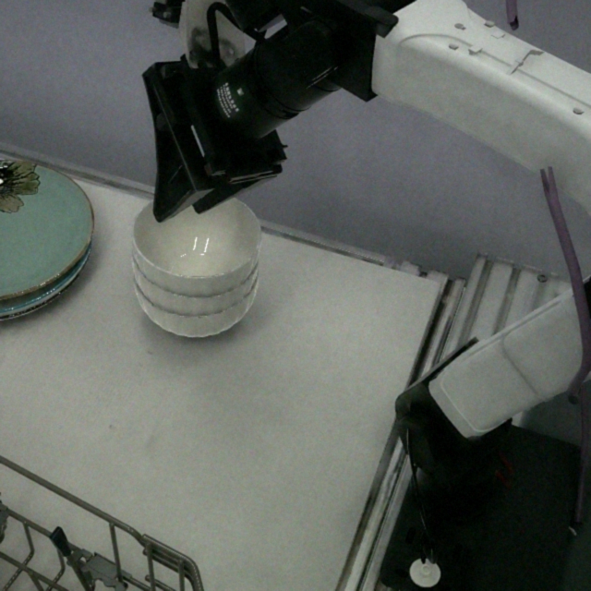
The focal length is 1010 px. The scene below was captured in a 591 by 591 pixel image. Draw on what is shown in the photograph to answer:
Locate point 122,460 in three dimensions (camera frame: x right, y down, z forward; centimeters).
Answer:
(-15.4, 14.7, 89.7)

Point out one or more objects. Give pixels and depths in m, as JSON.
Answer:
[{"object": "grey wire dish rack", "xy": [112, 572], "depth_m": 0.740}, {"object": "white bowl", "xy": [182, 322], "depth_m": 0.931}]

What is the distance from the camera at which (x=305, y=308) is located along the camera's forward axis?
3.367 feet

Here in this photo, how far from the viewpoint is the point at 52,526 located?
850 millimetres

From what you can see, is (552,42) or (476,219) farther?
(476,219)

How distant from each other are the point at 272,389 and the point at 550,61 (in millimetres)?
475

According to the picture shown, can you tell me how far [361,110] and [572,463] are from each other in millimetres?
399

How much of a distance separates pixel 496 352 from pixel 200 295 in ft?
1.039

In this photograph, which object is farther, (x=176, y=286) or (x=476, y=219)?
(x=476, y=219)

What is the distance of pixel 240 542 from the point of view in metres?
0.849

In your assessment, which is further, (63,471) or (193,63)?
(63,471)

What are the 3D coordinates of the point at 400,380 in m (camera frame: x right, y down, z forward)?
(0.101, 0.082, 0.971)

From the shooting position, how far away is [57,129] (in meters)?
1.189

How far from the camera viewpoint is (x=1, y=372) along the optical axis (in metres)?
0.954

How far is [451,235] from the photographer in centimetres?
109.1

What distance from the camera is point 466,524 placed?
0.847m

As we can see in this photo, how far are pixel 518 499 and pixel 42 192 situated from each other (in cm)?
58.5

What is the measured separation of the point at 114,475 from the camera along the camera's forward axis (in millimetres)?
886
